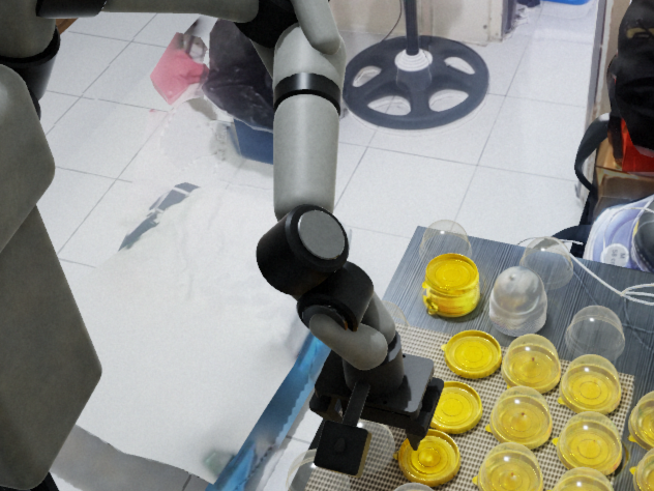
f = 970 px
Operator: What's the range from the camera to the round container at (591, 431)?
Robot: Roughly 39.6 inches.
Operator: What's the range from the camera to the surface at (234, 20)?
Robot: Roughly 37.1 inches.
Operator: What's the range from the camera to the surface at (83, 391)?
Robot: Roughly 41.0 inches.
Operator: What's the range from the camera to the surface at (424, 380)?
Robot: Roughly 35.8 inches.
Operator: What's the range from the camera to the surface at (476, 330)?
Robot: Roughly 46.0 inches.
